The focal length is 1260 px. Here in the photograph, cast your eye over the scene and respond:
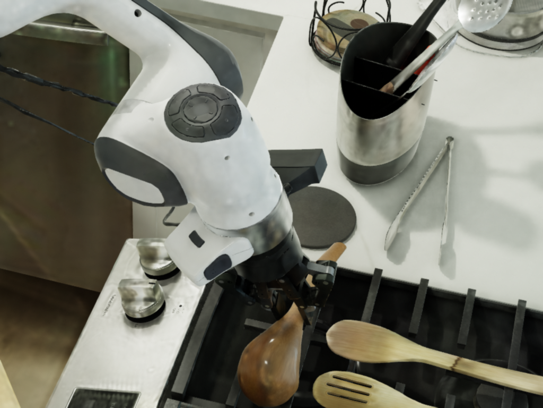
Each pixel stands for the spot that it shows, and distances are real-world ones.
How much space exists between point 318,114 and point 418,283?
34.0cm

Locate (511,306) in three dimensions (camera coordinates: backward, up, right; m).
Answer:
(-1.526, -0.124, 0.292)

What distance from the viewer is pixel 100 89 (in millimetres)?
2202

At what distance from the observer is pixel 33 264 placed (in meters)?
2.579

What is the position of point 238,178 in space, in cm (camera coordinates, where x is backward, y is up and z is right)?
(-117.2, 2.3, -3.1)

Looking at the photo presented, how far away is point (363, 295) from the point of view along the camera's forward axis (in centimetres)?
156.4

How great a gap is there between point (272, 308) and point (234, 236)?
18.9 cm

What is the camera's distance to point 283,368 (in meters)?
1.362

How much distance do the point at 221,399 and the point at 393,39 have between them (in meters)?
0.585

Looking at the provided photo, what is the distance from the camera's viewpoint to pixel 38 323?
2.674 m

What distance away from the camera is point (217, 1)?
1981 millimetres

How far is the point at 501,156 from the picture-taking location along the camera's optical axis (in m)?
1.754

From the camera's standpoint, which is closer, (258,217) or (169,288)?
(258,217)

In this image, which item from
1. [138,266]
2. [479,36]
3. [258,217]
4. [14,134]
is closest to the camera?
[258,217]

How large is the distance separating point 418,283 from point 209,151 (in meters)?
0.492

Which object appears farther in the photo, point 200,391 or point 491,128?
point 491,128

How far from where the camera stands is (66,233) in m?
2.486
